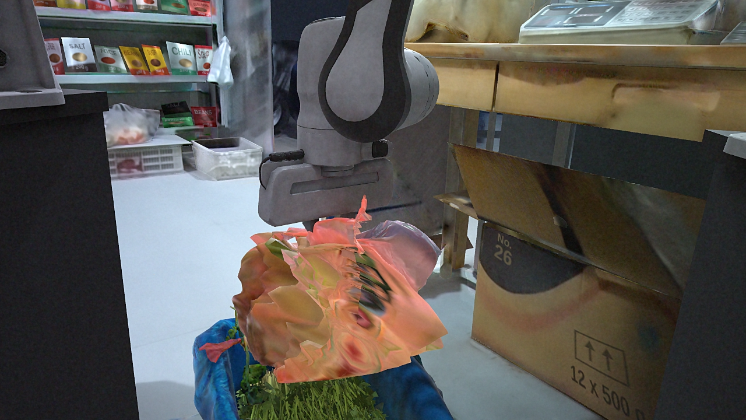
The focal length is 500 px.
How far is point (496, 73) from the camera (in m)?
0.849
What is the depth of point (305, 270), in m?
0.687
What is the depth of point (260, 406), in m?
0.855
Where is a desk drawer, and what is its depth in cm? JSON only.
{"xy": [569, 93], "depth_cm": 74.9}
